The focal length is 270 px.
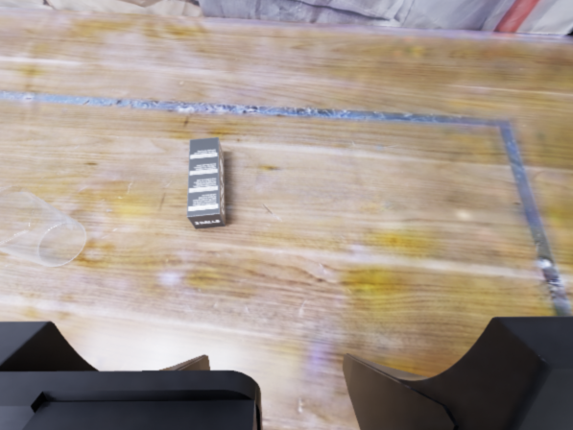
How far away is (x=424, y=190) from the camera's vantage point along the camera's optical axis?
1.383 ft

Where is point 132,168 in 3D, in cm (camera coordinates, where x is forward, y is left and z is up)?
(42.6, 24.8, 7.4)

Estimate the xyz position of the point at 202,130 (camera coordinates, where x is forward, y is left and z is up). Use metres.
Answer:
(0.464, 0.145, 0.145)

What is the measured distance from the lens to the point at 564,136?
0.475 m

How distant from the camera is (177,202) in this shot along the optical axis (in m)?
0.401

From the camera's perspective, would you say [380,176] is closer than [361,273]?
No

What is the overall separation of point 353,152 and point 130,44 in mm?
515

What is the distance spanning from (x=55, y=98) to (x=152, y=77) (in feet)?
0.587

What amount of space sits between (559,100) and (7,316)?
3.015 ft

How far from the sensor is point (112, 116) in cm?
47.2

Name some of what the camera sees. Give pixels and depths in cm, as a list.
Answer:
- golf ball box (206, 176): 37.3 cm
- clear beaker (54, 244): 31.9 cm

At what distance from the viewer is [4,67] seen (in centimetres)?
52.2

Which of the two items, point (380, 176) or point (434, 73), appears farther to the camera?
point (434, 73)

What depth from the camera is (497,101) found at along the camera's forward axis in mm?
508

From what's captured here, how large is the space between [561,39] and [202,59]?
730 mm

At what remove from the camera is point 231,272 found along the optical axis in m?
0.357

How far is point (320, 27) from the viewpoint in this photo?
1.952 ft

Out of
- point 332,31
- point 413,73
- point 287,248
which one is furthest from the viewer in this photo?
point 332,31
